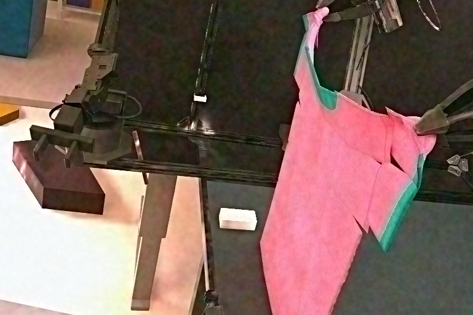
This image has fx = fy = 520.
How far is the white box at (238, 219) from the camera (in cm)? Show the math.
Actual size ≈ 7.3 cm
Opposite edges: (219, 217), (256, 221)
Size in the image = √((256 − 219)² + (221 − 217)²) = 37 px
Depth = focal length × actual size ÷ size in the image = 520 × 7.3 ÷ 37 = 102.6 cm
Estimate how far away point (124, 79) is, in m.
1.28
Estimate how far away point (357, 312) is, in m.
0.89
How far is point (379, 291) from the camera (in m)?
0.95
